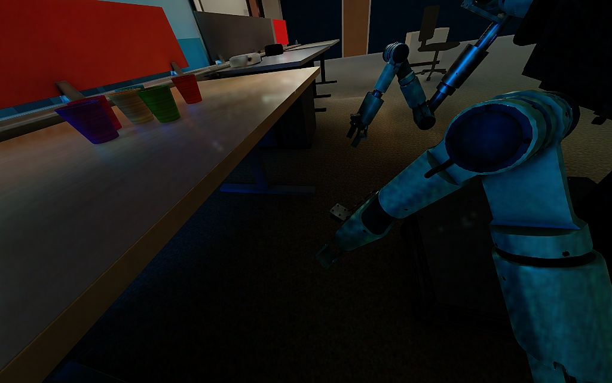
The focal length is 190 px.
Input: Please compute the straight-line distance between the green plastic cup near (153,96) and the orange-red plastic cup near (190,93). In meters, please.
Output: 0.217
Input: Looking at this photo, what's the depth of the purple plastic cup near (87,113)? In meters, please.
Output: 0.412
Input: Could you estimate how far the orange-red plastic cup near (190,93) is from the camera? In meters, please.
Output: 0.659
